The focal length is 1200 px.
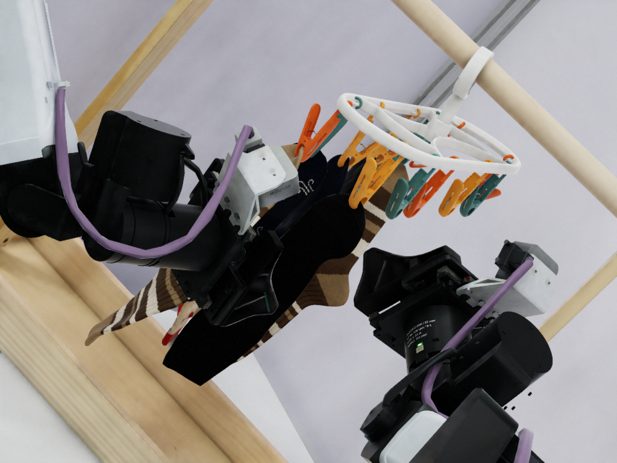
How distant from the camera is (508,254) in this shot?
0.98 meters

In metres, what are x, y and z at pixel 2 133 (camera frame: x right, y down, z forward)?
(-0.253, -0.081, 0.988)

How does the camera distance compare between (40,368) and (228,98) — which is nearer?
(40,368)

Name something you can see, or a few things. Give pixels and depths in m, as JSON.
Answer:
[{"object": "white clip hanger", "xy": [414, 147], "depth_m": 1.199}, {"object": "brown striped sock", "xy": [148, 298], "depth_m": 1.234}]

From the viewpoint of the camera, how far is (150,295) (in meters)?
1.23

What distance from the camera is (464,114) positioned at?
170.1 centimetres

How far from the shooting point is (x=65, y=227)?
0.98m

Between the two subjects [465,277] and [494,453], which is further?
[465,277]

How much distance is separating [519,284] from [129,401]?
1.923ft

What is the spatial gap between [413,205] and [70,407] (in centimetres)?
42.1

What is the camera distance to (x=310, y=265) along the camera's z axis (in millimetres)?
1171

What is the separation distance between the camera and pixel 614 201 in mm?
1195

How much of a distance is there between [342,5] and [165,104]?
26.6 cm

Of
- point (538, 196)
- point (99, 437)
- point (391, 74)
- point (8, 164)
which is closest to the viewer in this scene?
point (8, 164)

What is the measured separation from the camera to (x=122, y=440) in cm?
125.4

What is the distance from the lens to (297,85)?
1.63 m

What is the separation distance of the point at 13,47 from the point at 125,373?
0.56 meters

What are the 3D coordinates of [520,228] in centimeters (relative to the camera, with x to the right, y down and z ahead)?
(28.1, -0.4, 158.3)
